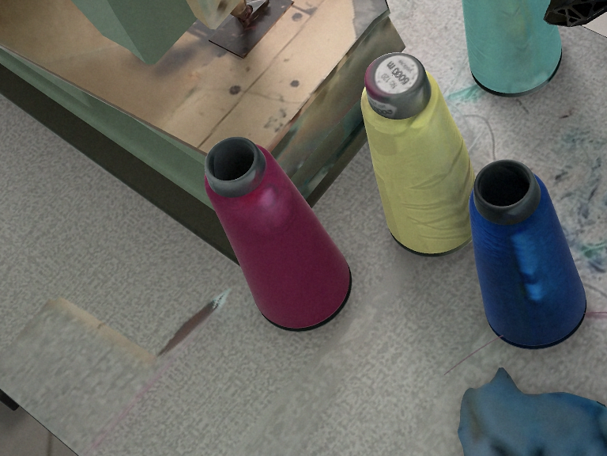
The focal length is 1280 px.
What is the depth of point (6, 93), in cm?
105.9
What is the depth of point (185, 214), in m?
0.951
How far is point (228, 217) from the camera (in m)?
0.784
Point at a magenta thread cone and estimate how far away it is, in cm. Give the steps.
Pixel: (273, 241)
Edge pixels: (236, 257), (310, 207)
Size in the image = √((310 − 236)² + (257 − 207)²) = 89 px
Real size ≈ 5.8 cm
Depth = focal length × real size / size in the image = 1280 × 5.8 / 89 = 83.4 cm
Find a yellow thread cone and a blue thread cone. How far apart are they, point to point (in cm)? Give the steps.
Yellow thread cone: at (419, 222), depth ≈ 85.5 cm
Blue thread cone: at (521, 311), depth ≈ 79.4 cm
Difference in the image plane ≈ 8.0 cm
Depth difference = 85.5 − 79.4 = 6.1 cm
Total distance = √(difference in the image plane² + depth difference²) = √(8.0² + 6.1²) = 10.1 cm
